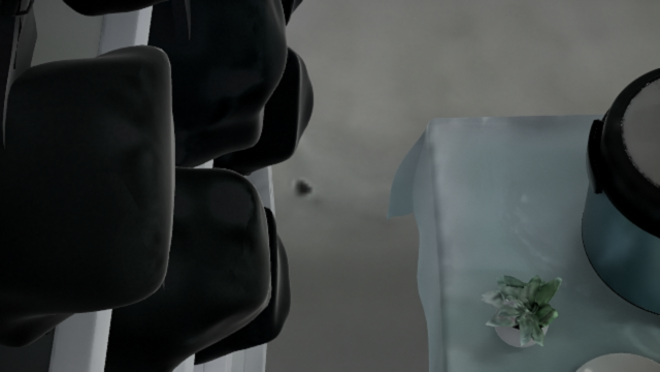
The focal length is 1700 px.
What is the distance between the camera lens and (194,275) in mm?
1370

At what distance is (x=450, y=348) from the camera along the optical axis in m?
2.12

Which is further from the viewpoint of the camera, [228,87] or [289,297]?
[289,297]

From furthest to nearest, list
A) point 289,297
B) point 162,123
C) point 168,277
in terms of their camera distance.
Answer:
point 289,297, point 168,277, point 162,123

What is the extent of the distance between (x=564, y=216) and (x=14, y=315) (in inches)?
52.50

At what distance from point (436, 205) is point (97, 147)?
1372mm

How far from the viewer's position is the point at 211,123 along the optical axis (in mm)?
1592

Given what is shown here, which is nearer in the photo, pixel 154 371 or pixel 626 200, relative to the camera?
pixel 154 371

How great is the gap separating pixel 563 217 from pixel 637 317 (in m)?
0.17

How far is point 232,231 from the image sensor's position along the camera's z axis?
1.39 metres

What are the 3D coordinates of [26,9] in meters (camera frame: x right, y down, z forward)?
(-0.156, -0.091, 0.877)

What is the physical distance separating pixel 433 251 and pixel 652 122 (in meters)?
0.39

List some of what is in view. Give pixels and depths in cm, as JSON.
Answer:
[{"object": "small green succulent", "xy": [519, 311], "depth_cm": 207.6}]

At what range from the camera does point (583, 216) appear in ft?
7.16

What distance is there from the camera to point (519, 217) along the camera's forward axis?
2.24 meters

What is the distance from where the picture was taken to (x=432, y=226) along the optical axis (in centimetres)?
228.5

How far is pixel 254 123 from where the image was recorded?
163.4 cm

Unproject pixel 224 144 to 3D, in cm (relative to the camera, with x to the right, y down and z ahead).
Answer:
(-10.2, -4.0, 164.4)
